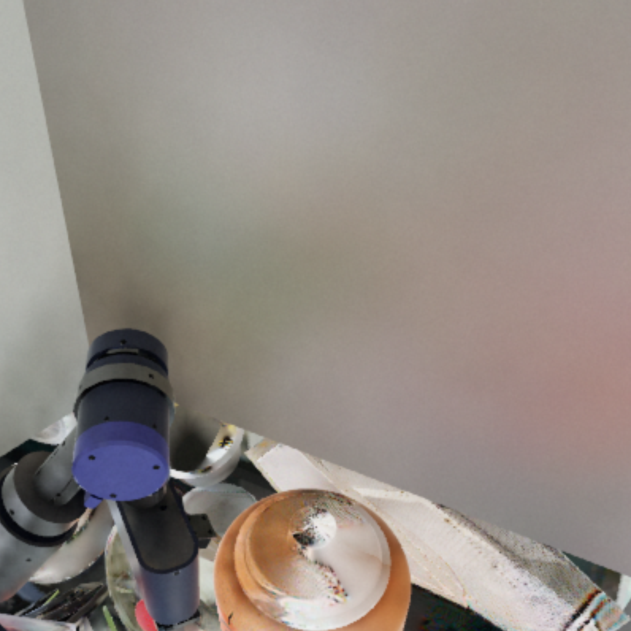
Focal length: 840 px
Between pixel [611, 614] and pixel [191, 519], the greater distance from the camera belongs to pixel [611, 614].
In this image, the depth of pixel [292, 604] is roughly 0.726 m.
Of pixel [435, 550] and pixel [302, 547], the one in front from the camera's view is pixel [302, 547].
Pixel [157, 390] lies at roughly 0.533 m from the camera.
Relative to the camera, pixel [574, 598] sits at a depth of 0.942 m.
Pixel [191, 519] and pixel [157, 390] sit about 0.246 m from each other.
